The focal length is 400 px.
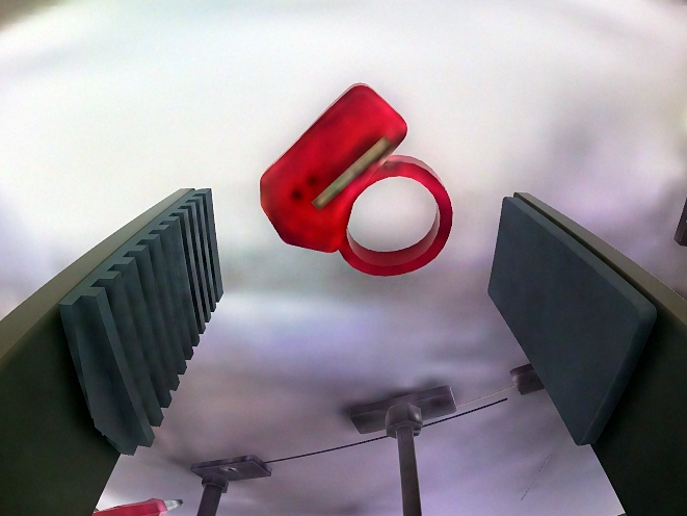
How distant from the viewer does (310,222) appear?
90 mm

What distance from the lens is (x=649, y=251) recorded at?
0.104 m

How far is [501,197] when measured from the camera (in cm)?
9.5

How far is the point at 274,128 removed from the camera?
86 millimetres

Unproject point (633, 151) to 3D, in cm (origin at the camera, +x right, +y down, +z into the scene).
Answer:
(7.9, -2.9, 8.7)

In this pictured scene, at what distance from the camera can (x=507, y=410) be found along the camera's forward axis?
142mm

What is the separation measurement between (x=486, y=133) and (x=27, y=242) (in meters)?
0.138

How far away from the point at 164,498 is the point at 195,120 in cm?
22.1

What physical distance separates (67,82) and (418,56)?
8.5 centimetres

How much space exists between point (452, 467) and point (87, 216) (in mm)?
180

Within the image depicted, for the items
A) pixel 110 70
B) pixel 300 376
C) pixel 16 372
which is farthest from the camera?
pixel 300 376

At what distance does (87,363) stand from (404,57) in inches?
3.15

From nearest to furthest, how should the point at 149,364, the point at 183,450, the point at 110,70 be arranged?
the point at 149,364, the point at 110,70, the point at 183,450

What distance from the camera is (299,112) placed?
8.4 centimetres

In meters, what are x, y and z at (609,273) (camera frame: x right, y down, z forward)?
(0.035, 0.002, 0.044)

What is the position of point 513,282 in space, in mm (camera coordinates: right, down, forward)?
(33, 5, 72)

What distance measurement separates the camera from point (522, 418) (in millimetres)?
146

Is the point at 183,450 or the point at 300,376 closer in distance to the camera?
the point at 300,376

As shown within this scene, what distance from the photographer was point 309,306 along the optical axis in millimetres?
113

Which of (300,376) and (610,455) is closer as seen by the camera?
(610,455)

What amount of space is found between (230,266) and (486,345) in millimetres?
84

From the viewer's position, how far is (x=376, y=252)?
102 mm

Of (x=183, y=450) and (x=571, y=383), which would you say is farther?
(x=183, y=450)
